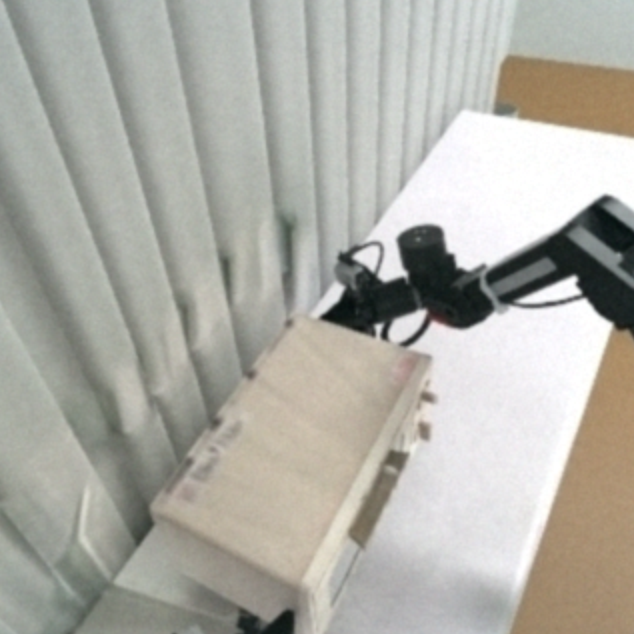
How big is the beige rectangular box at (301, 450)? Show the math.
Physical size ~ 38.1 cm
Edges: (224, 597), (363, 334)
Size in the image = sqrt((363 - 224)**2 + (597 - 334)**2) = 297 px
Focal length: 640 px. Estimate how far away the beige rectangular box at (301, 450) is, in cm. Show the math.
Depth = focal length * physical size / size in the image = 640 * 38.1 / 297 = 82.1 cm
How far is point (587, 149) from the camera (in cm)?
146.1
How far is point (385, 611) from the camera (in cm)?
81.8
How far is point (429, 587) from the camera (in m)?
0.832
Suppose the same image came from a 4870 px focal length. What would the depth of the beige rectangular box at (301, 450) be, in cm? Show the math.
Depth = focal length * physical size / size in the image = 4870 * 38.1 / 297 = 624.7 cm
